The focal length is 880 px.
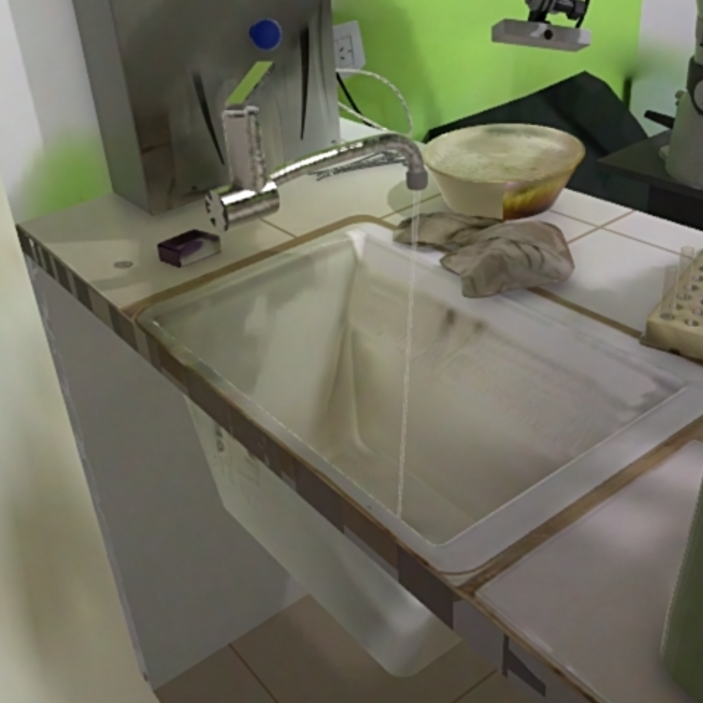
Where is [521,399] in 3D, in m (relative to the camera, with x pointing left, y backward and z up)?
(-0.168, -0.897, -0.047)

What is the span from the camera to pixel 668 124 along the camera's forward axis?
121.3 centimetres

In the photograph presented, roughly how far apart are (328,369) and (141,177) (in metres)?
0.356

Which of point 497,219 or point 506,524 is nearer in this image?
point 506,524

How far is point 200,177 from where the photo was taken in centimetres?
118.2

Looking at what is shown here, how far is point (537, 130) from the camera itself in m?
1.161

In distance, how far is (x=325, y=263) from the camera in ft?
3.449

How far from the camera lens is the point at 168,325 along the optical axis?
942mm

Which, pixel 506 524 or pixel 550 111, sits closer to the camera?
pixel 506 524

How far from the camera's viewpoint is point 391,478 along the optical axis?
107.4 centimetres

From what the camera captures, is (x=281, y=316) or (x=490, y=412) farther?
(x=281, y=316)

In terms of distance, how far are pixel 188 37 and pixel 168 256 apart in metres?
0.291

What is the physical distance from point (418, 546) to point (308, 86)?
0.797m

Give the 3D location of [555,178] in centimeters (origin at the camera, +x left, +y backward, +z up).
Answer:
(-23.6, -104.0, 20.1)

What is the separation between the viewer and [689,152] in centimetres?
112.5

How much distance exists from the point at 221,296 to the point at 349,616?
36.7 centimetres

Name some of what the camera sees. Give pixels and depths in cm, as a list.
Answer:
- cloth towel (527, 247): 95.2 cm
- cream round container (458, 165): 112.2 cm
- chrome tap (230, 211): 65.2 cm

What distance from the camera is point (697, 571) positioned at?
48.6 centimetres
